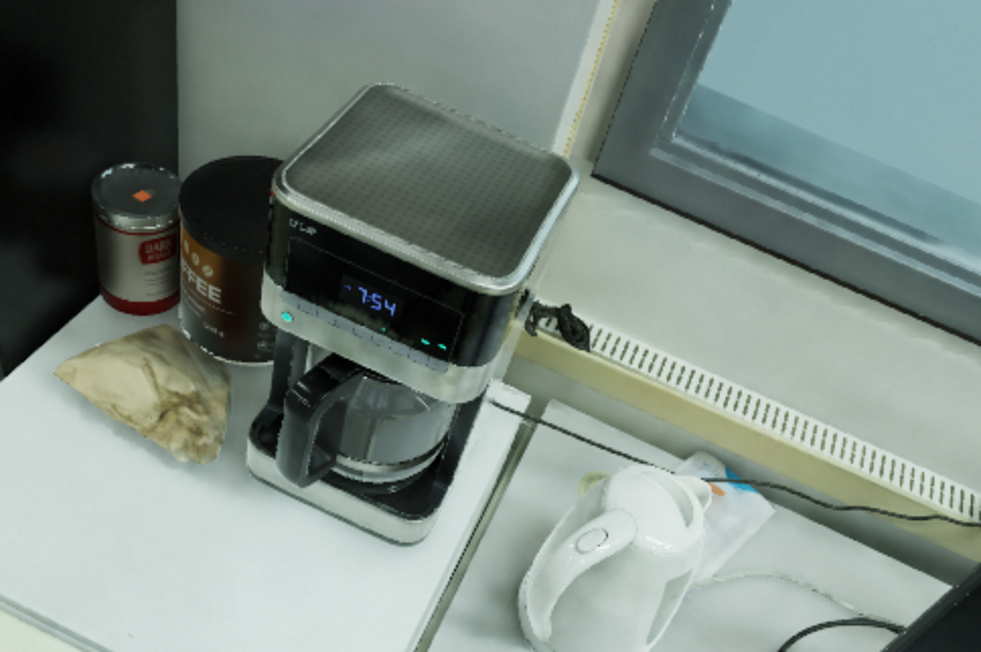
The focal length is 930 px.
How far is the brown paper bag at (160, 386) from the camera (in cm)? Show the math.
True span ≈ 15.1 cm
Endpoints: (103, 344), (224, 433)
Span in pixels = √((224 - 103)² + (433 - 344)²) = 150 px
Depth = focal length × true span / span in pixels = 930 × 15.1 / 150 = 93.6 cm
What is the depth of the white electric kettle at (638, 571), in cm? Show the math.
True span ≈ 14.8 cm
Endpoints: (553, 529), (685, 595)
Span in pixels = √((685 - 553)² + (595 - 529)²) = 148 px
Depth = focal length × true span / span in pixels = 930 × 14.8 / 148 = 93.0 cm
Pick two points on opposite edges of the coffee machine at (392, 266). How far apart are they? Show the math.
True span ≈ 40.1 cm
Endpoints: (300, 501), (454, 109)
Span in pixels = √((454 - 300)² + (501 - 109)²) = 421 px
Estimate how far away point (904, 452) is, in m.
1.165
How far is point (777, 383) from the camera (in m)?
1.167
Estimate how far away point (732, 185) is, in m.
1.006
